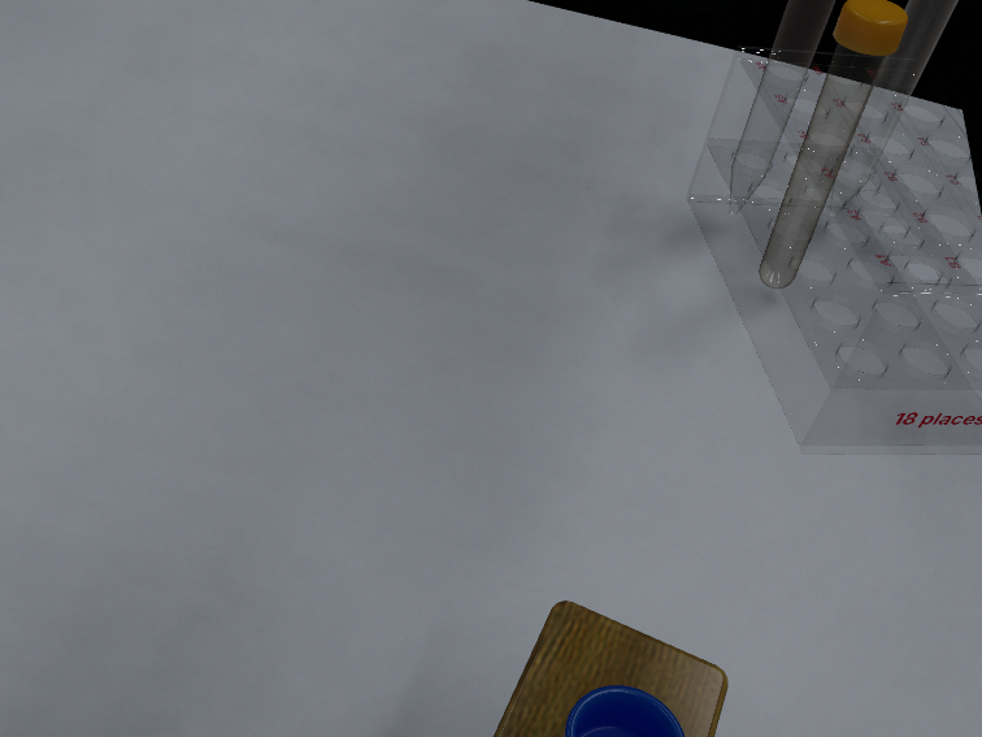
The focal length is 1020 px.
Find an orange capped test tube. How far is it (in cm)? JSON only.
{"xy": [851, 83], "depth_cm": 34.1}
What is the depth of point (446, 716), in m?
0.268
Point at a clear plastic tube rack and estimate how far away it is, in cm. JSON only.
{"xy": [873, 385], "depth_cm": 33.0}
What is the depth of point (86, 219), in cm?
38.8
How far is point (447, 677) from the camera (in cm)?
27.6
